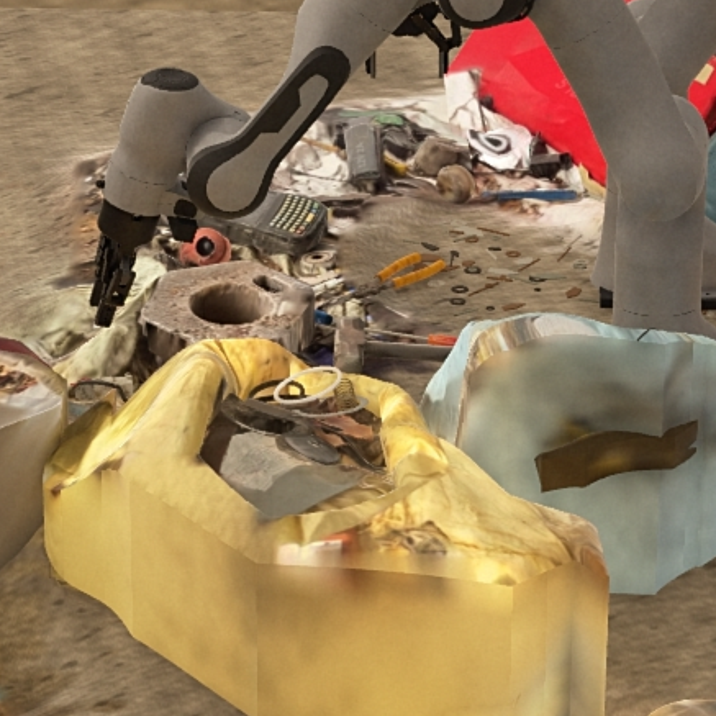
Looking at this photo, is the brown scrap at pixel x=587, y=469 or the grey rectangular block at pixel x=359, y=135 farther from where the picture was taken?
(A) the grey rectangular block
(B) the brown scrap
A
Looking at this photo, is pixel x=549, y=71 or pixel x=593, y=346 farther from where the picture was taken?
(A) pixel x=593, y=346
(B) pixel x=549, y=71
B
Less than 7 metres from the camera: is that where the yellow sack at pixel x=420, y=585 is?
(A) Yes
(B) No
A
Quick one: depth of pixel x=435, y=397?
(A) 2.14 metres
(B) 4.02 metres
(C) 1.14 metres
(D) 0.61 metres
B
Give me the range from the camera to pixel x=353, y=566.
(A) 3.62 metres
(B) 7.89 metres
A
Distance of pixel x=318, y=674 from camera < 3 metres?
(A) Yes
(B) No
B
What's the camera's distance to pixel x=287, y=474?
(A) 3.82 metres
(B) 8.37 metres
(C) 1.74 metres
A
